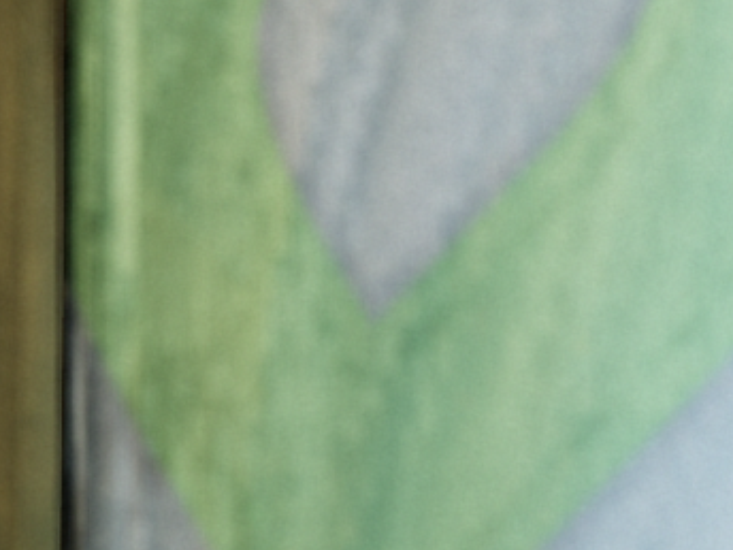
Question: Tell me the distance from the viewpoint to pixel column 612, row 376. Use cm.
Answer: about 6.1 cm

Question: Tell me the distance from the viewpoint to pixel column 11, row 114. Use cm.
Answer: about 5.9 cm

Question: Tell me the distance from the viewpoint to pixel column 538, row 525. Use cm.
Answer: about 5.8 cm

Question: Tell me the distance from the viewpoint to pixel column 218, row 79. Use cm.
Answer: about 6.1 cm

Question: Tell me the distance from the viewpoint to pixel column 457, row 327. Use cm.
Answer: about 5.9 cm

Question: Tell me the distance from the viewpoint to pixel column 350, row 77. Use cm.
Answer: about 6.1 cm

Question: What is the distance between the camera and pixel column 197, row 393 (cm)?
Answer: about 5.7 cm

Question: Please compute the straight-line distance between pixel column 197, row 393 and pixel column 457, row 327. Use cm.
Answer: about 1.0 cm

